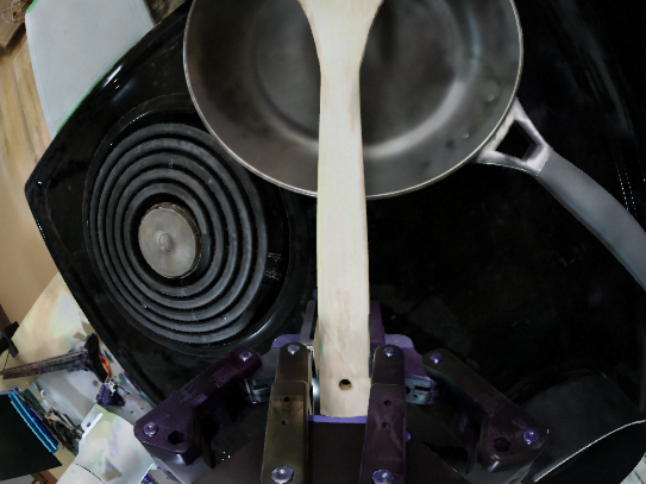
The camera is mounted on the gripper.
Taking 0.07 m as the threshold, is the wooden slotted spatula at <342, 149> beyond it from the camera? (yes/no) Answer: yes
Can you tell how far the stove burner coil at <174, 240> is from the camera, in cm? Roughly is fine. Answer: The camera is 24 cm from the stove burner coil at <174, 240>.
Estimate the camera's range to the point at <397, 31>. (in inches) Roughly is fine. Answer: Somewhere near 7 in.
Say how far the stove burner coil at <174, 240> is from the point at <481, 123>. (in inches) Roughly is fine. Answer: That's roughly 9 in.
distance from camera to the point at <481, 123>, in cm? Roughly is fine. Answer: It's 17 cm away.
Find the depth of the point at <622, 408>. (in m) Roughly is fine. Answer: It's 0.17 m away.
